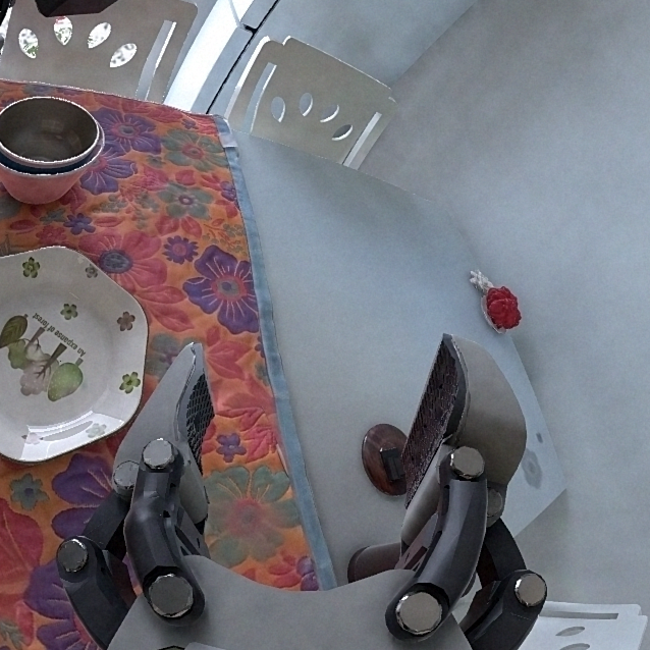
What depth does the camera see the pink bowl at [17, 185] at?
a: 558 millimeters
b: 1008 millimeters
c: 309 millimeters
c: 309 millimeters
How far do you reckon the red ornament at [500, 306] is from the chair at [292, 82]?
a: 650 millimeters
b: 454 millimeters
a: 650 millimeters
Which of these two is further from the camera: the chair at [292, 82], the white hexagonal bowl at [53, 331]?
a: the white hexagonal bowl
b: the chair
b: the chair
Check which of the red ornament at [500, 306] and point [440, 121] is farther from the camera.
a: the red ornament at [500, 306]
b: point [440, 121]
b: point [440, 121]
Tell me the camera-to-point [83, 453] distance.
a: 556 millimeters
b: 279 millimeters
b: 279 millimeters
